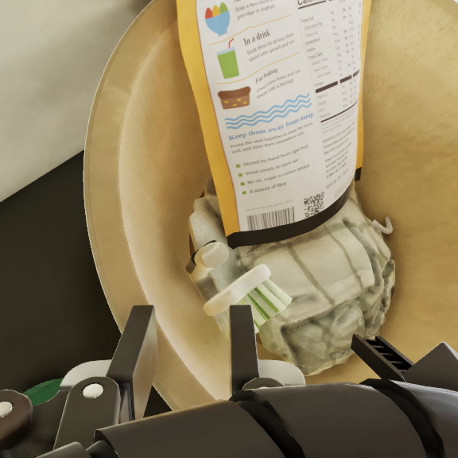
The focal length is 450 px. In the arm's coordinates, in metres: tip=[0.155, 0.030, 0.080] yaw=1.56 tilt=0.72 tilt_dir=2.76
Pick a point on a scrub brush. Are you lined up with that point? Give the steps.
Scrub brush: at (256, 295)
Going straight down, the gripper lands at: (167, 336)
Offset right in the image ≈ 0.053 m
Offset up in the image ≈ 0.024 m
Image right, in the arm's axes = (cos(yaw), sin(yaw)) = (cos(1.56), sin(1.56)) = (0.011, 1.000)
Image up, in the arm's axes = (-sin(yaw), cos(yaw)) = (-1.000, 0.011)
Move = offset right · image right + offset up · image up = 0.053 · (0.011, 1.000) + 0.024 · (-1.000, 0.011) = (-0.023, 0.053) m
Goal = tip + move = (0.155, 0.030) + (-0.023, 0.053) = (0.132, 0.083) m
Length of the move = √((-0.023)² + 0.053²) = 0.058 m
Lined up (within 0.02 m)? 0.058 ≥ 0.02, so no
